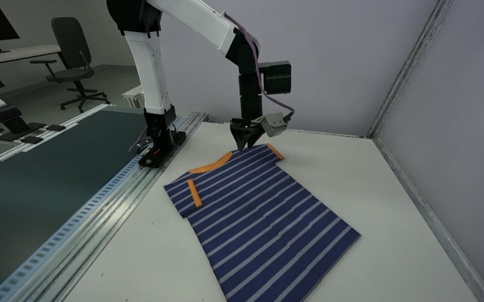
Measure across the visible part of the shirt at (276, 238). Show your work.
Physical size ≈ 41.3 cm
Opposite edges: (229, 152), (308, 295)
Size in pixels = √((308 − 229)² + (295 − 152)²) = 163 px
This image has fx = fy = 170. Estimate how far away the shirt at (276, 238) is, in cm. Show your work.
Distance = focal length × physical size ÷ size in pixels = 170 × 41.3 ÷ 163 = 43.1 cm
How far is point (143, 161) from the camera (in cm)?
54.4
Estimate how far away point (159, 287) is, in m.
0.316
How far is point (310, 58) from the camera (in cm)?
62.9
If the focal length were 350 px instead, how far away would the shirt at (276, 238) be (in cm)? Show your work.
Distance = focal length × physical size ÷ size in pixels = 350 × 41.3 ÷ 163 = 88.7 cm
